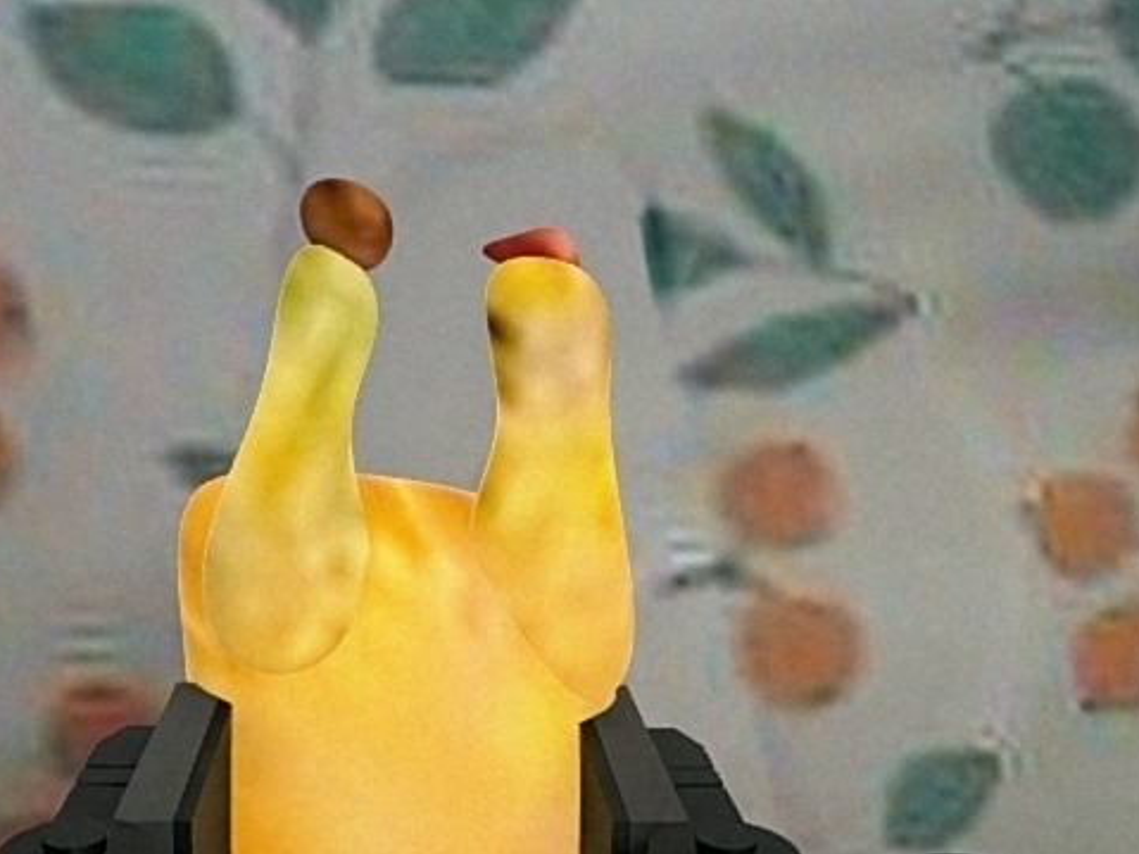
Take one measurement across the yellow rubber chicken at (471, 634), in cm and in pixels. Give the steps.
Real size: about 4.7 cm
Edge pixels: (185, 658), (634, 621)
Size in pixels = sqrt((634 - 185)^2 + (658 - 621)^2) = 451 px
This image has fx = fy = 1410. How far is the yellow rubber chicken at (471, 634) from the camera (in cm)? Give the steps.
Depth = focal length * real size / size in pixels = 1410 * 4.7 / 451 = 14.7 cm
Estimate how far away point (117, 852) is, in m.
0.109
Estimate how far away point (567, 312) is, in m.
0.143
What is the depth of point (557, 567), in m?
0.141
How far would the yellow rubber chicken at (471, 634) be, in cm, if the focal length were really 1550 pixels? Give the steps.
Depth = focal length * real size / size in pixels = 1550 * 4.7 / 451 = 16.2 cm
